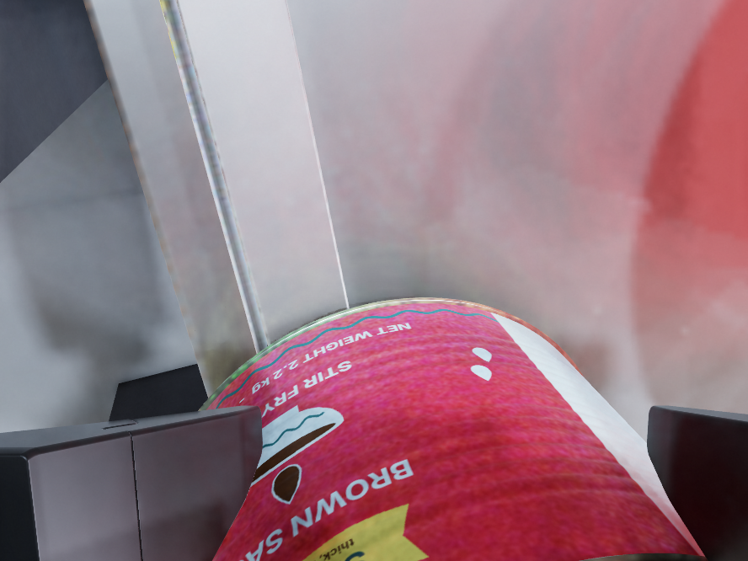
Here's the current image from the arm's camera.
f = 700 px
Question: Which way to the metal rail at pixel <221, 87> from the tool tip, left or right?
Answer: Left

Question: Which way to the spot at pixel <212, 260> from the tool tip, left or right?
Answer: Left

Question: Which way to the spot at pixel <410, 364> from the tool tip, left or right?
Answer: Left

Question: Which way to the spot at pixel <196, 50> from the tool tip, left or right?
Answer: Left

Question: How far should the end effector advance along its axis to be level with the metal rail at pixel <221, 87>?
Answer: 57 millimeters

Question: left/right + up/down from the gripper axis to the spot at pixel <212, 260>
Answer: Left by 76 millimeters / up by 17 millimeters

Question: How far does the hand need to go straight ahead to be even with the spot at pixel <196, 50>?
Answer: 53 millimeters

